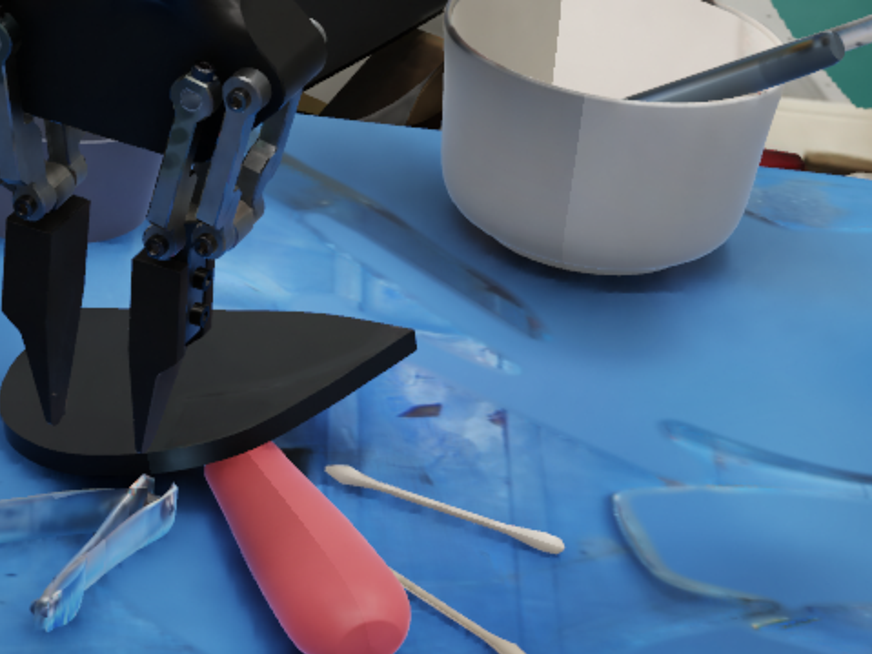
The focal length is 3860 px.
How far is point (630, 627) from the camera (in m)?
1.00
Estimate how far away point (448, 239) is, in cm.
120.9
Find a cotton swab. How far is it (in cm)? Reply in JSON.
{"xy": [483, 634], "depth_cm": 98.4}
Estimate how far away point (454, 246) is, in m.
1.20
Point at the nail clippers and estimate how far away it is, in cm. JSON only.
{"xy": [113, 540], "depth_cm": 99.0}
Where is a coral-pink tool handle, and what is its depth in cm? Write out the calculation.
Position in the image: (341, 580)
Edge pixels: (258, 586), (351, 524)
Size in the image = √((351 - 258)² + (586 - 524)²) = 112 px
Actual size ≈ 2.9 cm
Depth = focal length · actual size / size in the image = 3860 · 2.9 / 112 = 99.9 cm
